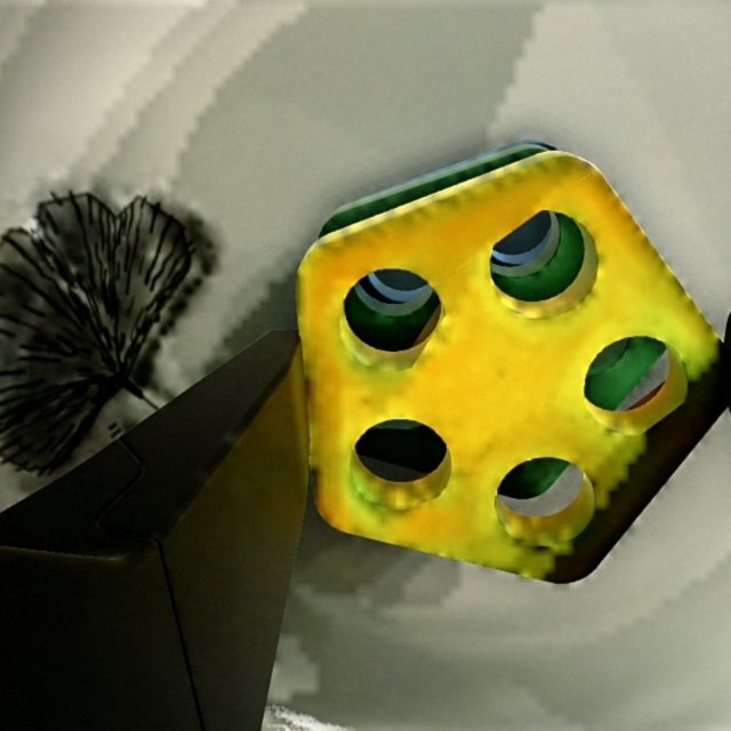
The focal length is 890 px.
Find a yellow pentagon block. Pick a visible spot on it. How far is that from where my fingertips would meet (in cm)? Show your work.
Where the fingertips would meet: pixel (501, 359), depth ≈ 11.1 cm
Yellow pentagon block: pixel (538, 407), depth ≈ 10.6 cm
Forward = object depth - fingertip depth = 10.6 - 11.1 = -0.5 cm
Right of the fingertips ≈ 0.4 cm
Down from the fingertips ≈ 0.6 cm
Total distance = √(forward² + right² + down²) = √((-0.5)² + 0.4² + 0.6²) = 0.9 cm
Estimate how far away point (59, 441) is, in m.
0.14
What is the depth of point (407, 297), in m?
0.14
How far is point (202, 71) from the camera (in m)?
0.13
